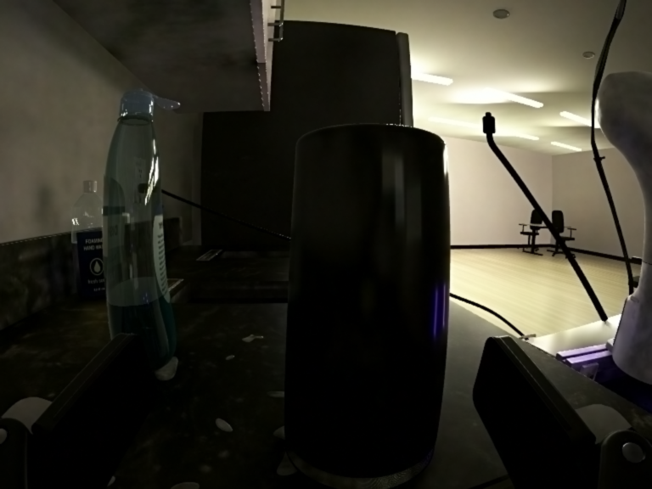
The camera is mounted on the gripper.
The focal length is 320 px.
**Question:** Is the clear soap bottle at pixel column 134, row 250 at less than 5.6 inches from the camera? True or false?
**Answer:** False

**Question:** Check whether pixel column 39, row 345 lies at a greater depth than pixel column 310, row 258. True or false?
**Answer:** True

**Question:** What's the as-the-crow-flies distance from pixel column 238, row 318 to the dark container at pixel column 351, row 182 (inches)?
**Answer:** 11.9 inches

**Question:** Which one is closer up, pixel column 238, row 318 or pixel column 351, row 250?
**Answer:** Pixel column 351, row 250

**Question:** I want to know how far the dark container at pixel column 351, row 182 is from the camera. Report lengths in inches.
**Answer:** 4.5 inches

